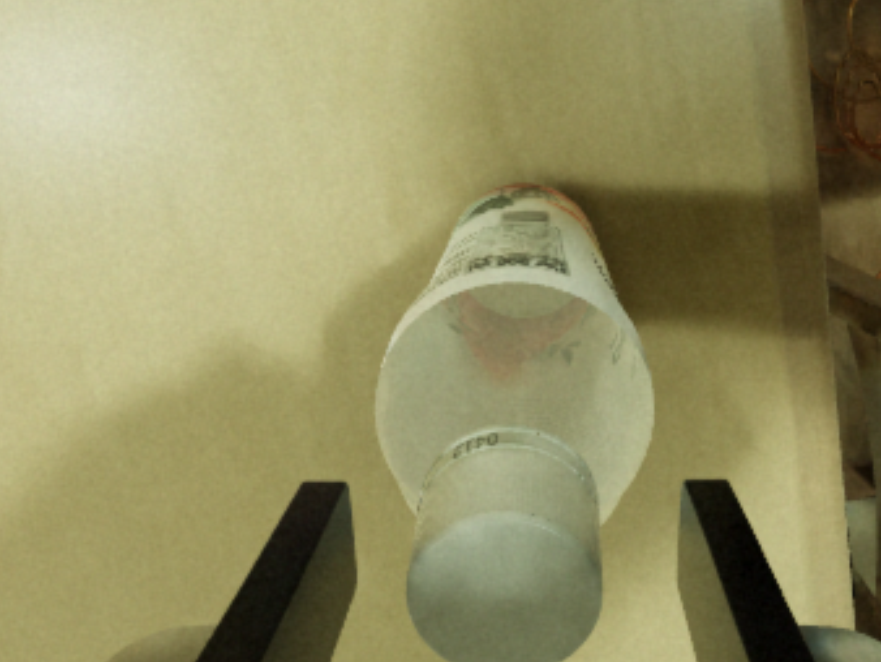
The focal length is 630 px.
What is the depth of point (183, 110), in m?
0.277
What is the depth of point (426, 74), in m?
0.273
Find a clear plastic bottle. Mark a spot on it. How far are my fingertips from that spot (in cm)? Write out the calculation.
Where the fingertips would meet: pixel (516, 520), depth ≈ 10.7 cm
Clear plastic bottle: pixel (509, 327), depth ≈ 12.7 cm
Ahead = object depth - fingertip depth = 12.7 - 10.7 = 2.0 cm
Right of the fingertips ≈ -0.2 cm
Down from the fingertips ≈ -3.1 cm
Straight-line distance = √(ahead² + right² + down²) = √(2.0² + (-0.2)² + (-3.1)²) = 3.7 cm
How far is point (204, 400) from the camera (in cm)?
31.4
